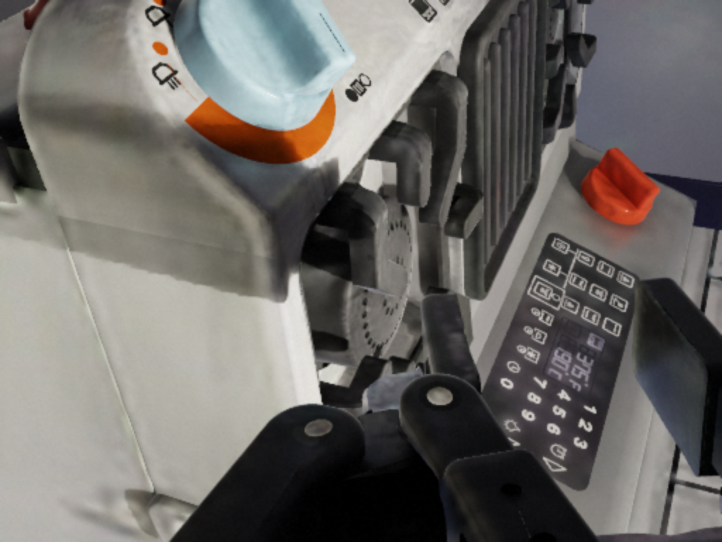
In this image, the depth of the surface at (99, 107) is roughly 0.195 meters.
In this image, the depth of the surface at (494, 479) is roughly 0.099 meters.
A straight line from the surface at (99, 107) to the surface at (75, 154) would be 0.016 meters long.
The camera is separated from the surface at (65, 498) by 0.321 meters.
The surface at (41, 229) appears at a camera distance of 0.228 meters.
